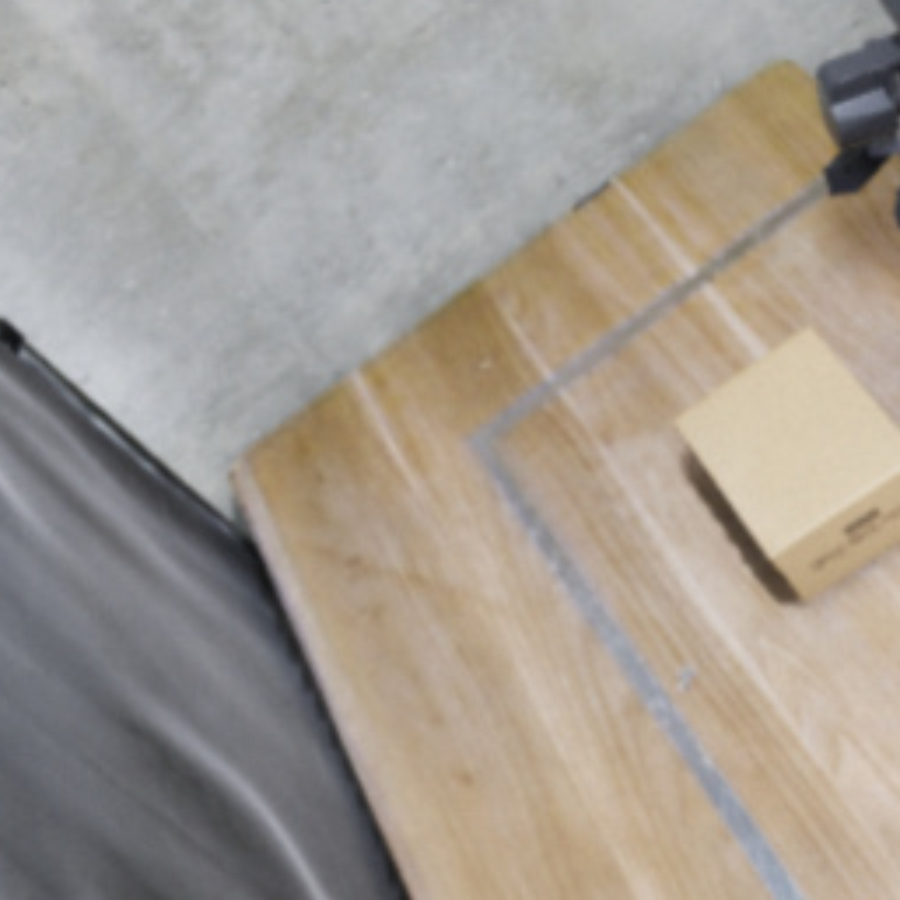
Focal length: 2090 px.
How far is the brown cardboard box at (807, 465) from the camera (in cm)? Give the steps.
True span ≈ 14.1 cm
Opposite edges: (739, 514), (882, 413)
Apparent span = √((882 − 739)² + (514 − 413)²) = 175 px
Distance from the camera = focal length × true span ÷ apparent span = 2090 × 14.1 ÷ 175 = 168.4 cm
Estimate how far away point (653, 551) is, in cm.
184.4
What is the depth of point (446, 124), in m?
2.115
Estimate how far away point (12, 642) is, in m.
1.330
